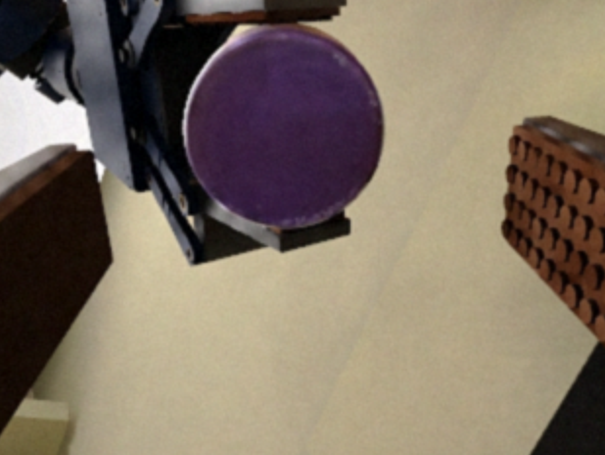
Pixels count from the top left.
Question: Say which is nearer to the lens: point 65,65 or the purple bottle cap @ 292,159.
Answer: the purple bottle cap @ 292,159

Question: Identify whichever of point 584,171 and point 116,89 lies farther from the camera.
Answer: point 116,89

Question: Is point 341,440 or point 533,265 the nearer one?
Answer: point 533,265

